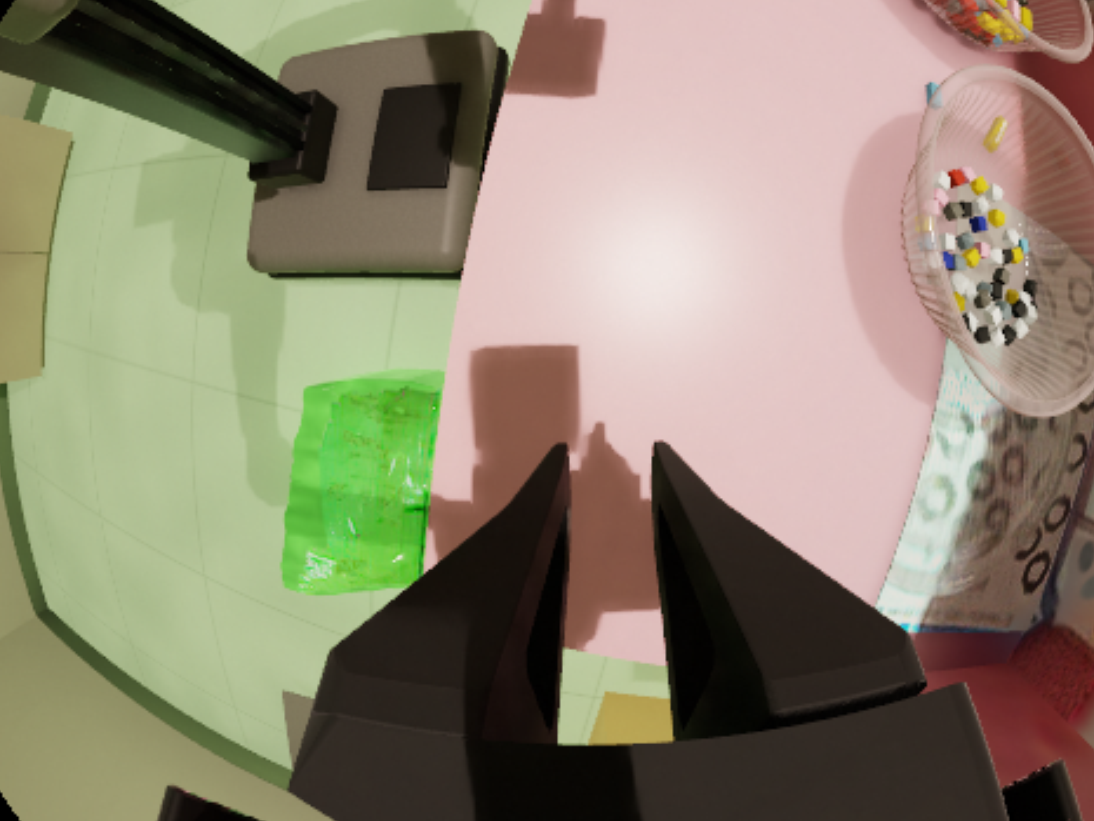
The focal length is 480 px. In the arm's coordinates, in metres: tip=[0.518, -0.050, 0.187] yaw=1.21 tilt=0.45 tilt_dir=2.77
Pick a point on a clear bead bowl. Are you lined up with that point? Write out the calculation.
Clear bead bowl: at (972, 24)
Where the gripper would land: (604, 398)
Gap right in the image ≈ 0.218 m
Gap up in the image ≈ 0.215 m
Image right, in the arm's axes = (cos(yaw), sin(yaw)) = (cos(1.21), sin(1.21)) = (0.353, 0.936)
Image up, in the arm's axes = (-sin(yaw), cos(yaw)) = (-0.936, 0.353)
Move = gap right × image right + gap up × image up = 0.218 × (0.353, 0.936) + 0.215 × (-0.936, 0.353) = (-0.124, 0.280) m
New position = tip + move = (0.518, -0.050) + (-0.124, 0.280) = (0.394, 0.230) m
Distance to move = √((-0.124)² + 0.280²) = 0.306 m
Lined up (within 0.02 m)? 0.306 ≥ 0.02, so no
